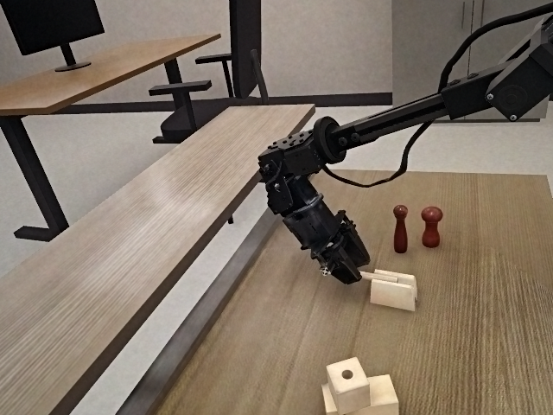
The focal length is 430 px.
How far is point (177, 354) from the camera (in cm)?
49.4
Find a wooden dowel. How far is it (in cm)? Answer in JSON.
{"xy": [364, 275], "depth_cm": 51.6}
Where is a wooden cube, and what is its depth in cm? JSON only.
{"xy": [353, 389], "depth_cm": 35.6}
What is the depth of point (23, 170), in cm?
202.3
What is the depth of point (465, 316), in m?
0.483
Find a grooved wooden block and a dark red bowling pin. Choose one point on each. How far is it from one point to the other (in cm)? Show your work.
Grooved wooden block: at (403, 294), depth ≈ 49.3 cm
Dark red bowling pin: at (402, 238), depth ≈ 58.1 cm
Offset in the image plane ≈ 6.3 cm
Depth offset = 58.1 − 49.3 = 8.8 cm
Straight-line distance = √(offset in the image plane² + depth offset²) = √(6.3² + 8.8²) = 10.8 cm
